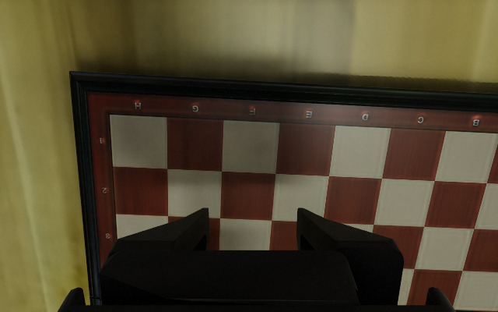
point [33, 14] fingertip range (mm)	190
end effector lateral offset to point [22, 200] (mm; positive means right)	-166
sideways move to point [242, 219] (mm; positive means right)	-6
